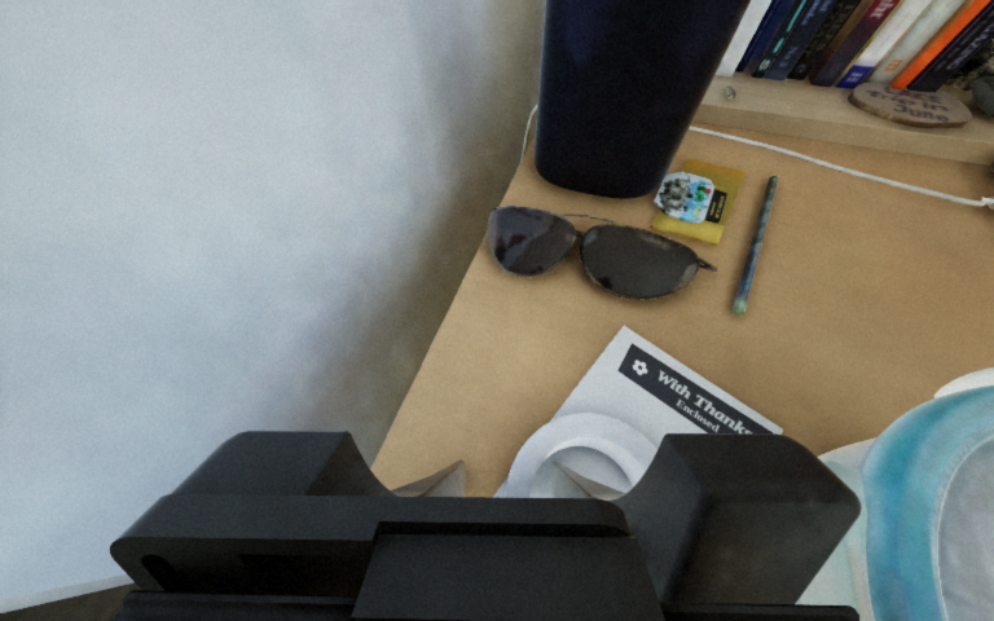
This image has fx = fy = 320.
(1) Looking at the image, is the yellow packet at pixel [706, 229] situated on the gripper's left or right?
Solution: Right
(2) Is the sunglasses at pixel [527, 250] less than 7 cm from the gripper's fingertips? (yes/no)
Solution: No
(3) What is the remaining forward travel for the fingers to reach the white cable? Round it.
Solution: 21 cm
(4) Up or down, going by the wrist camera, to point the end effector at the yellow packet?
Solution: Up
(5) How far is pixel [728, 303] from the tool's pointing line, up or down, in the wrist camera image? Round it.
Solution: Up 4 cm
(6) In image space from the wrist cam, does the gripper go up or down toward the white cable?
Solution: Up
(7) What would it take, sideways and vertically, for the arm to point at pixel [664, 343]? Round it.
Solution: Right 10 cm, then up 3 cm
